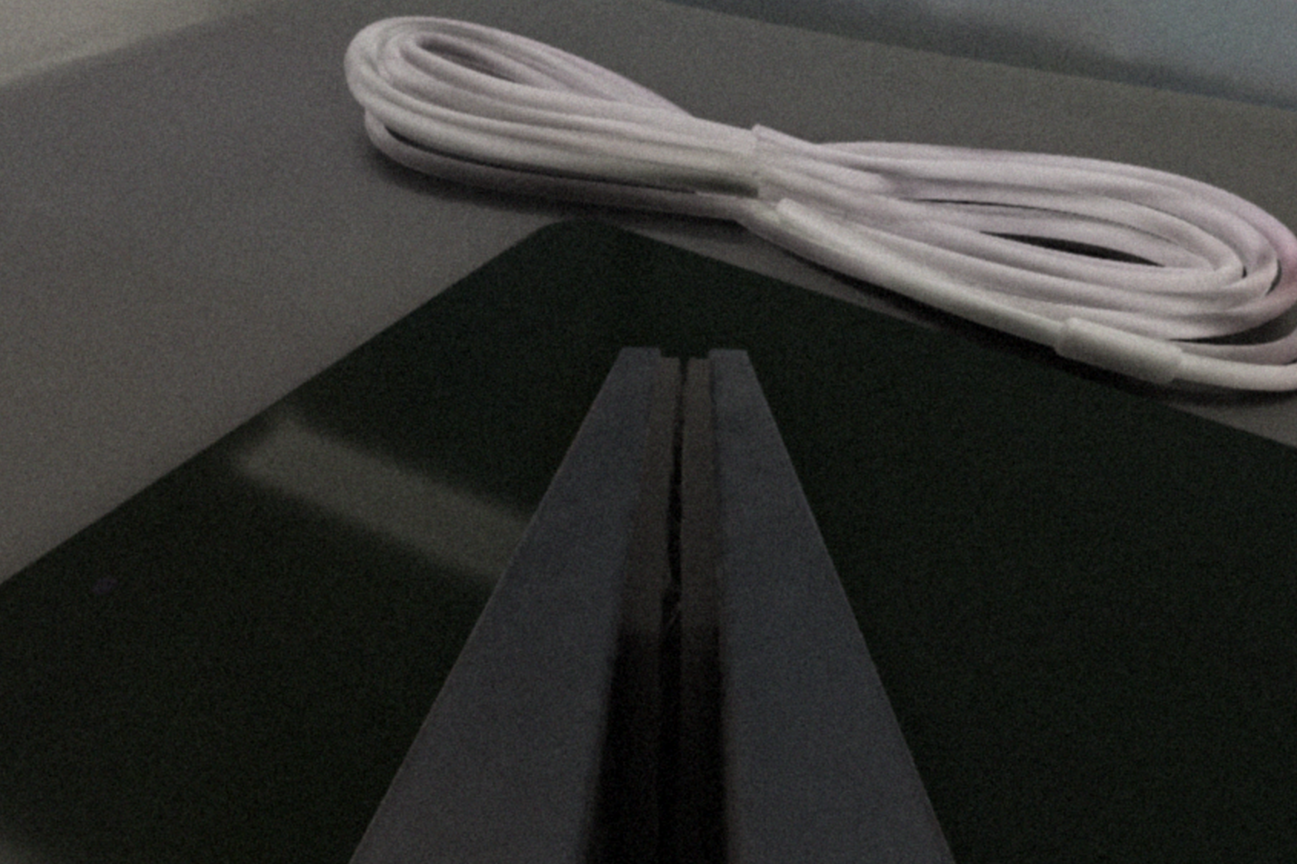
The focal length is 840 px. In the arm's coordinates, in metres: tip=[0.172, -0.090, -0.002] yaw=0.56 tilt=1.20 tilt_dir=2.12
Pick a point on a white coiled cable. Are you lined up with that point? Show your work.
White coiled cable: pixel (743, 178)
Where the gripper would land if lowered straight down: (681, 522)
Gap right in the image: about 0.010 m
Gap up in the image: about 0.079 m
Image right, in the arm's axes = (cos(yaw), sin(yaw)) = (cos(0.56), sin(0.56)) = (0.847, 0.531)
Image up, in the arm's axes = (-sin(yaw), cos(yaw)) = (-0.531, 0.847)
Move = gap right * image right + gap up * image up = 0.010 * (0.847, 0.531) + 0.079 * (-0.531, 0.847) = (-0.033, 0.072) m
Target = tip + move = (0.172, -0.090) + (-0.033, 0.072) = (0.139, -0.018) m
Length of the move = sqrt((-0.033)^2 + 0.072^2) = 0.079 m
Lined up (within 0.02 m)? 0.079 >= 0.02, so no
